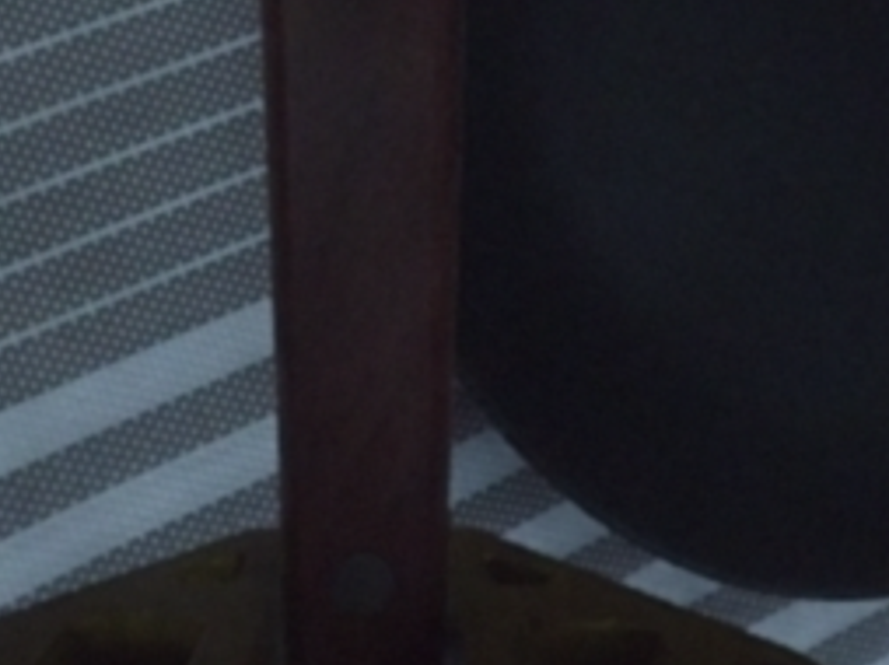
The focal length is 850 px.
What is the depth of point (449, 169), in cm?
6.5
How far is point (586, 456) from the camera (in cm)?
16.0
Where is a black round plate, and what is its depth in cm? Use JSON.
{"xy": [754, 33], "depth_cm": 18.4}
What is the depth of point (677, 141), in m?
0.180
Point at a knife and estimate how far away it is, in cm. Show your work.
Location: (369, 453)
Opposite edges: (277, 414), (451, 414)
Apparent size = 451 − 277 = 174 px
Real size ≈ 1.4 cm
Depth = focal length × real size ÷ apparent size = 850 × 1.4 ÷ 174 = 6.8 cm
